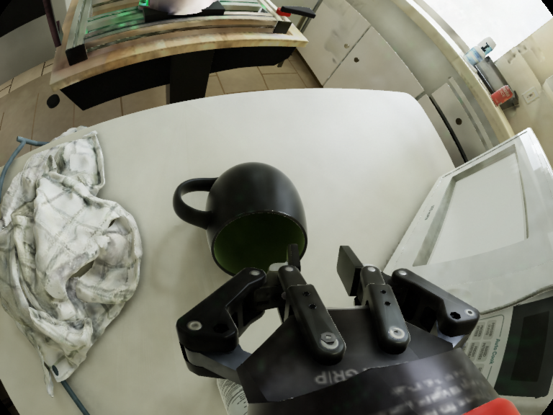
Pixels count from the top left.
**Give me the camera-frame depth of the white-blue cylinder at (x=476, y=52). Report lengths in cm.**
65.5

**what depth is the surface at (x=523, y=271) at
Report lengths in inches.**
4.7

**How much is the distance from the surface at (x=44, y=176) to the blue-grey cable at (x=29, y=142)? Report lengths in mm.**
137

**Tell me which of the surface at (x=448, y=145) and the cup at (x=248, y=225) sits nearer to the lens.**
cup at (x=248, y=225)

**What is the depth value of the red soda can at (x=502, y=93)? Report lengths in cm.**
62.5

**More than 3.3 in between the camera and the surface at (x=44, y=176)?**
yep

